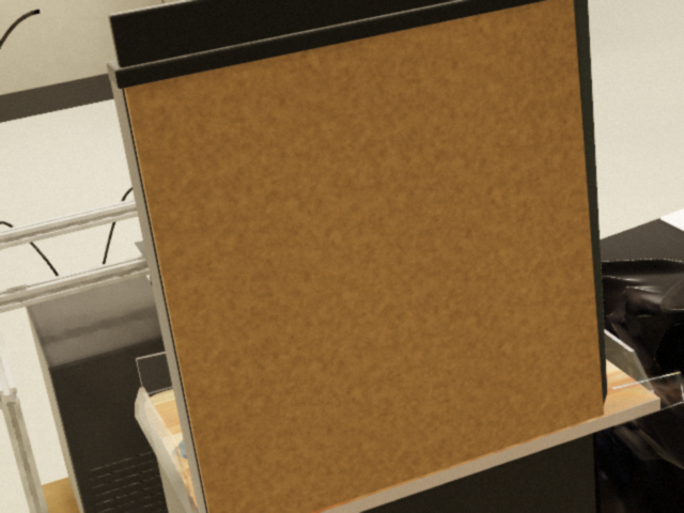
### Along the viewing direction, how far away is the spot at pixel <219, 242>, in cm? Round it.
78

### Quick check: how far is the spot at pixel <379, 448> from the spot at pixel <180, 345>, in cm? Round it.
19

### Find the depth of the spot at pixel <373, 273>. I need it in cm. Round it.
83

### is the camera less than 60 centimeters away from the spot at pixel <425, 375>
No.

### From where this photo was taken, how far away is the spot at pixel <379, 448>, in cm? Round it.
88

